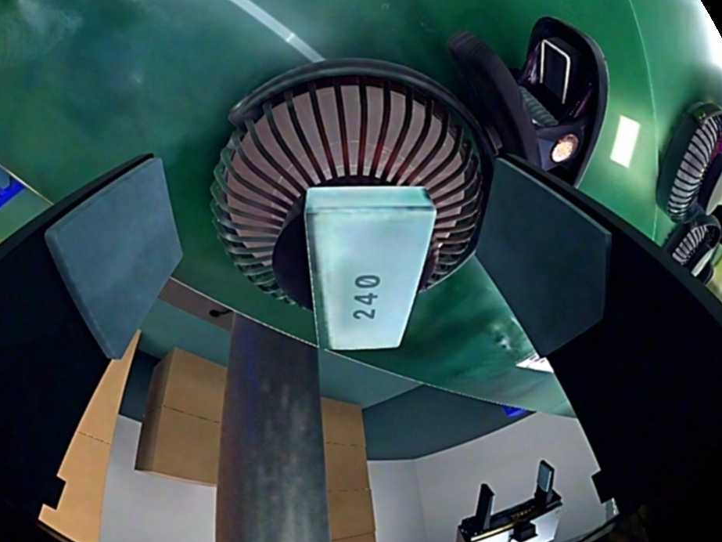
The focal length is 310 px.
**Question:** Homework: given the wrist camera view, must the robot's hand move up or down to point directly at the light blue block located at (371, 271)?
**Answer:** down

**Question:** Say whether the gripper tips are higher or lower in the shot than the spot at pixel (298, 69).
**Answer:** lower

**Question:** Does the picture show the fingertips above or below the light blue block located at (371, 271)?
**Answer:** above

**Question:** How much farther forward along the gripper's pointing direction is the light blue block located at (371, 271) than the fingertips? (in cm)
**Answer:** 2.4

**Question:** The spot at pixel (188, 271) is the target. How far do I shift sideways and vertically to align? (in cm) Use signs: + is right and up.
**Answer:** -10.8, -10.6

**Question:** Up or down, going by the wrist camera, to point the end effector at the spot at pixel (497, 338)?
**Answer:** down

